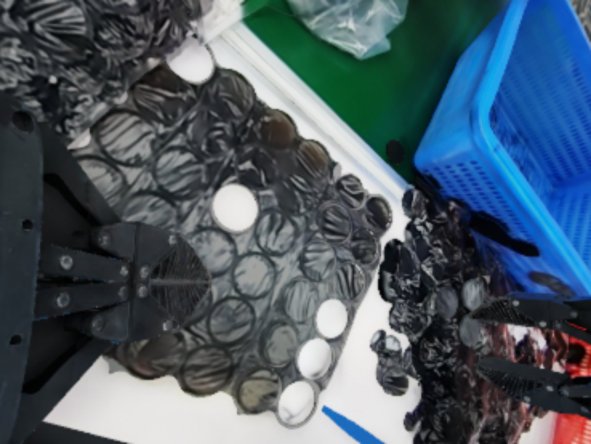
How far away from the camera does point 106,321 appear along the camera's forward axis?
4.34 inches

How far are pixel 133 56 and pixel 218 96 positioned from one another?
63 mm

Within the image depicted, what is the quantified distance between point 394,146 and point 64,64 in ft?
1.020

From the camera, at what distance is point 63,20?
23.0 cm

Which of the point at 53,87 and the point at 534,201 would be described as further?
the point at 534,201

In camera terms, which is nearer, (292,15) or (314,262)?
(314,262)

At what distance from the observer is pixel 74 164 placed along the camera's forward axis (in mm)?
108

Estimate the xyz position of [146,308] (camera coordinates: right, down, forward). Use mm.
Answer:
(-60, 37, 131)

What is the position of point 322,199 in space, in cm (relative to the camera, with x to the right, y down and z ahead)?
(2.8, -1.7, 31.7)

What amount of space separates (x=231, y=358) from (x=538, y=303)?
0.254 meters

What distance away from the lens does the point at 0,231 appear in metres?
0.067

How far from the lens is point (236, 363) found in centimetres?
25.4

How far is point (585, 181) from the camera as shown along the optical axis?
0.548 m

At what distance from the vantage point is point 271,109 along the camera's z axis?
306 millimetres

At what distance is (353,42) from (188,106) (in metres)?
0.204

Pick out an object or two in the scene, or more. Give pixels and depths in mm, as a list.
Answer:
- blue basket (550, 58): 455 mm
- dark grey sheet (250, 145): 290 mm

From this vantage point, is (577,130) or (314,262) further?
(577,130)

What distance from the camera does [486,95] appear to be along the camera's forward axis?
11.18 inches
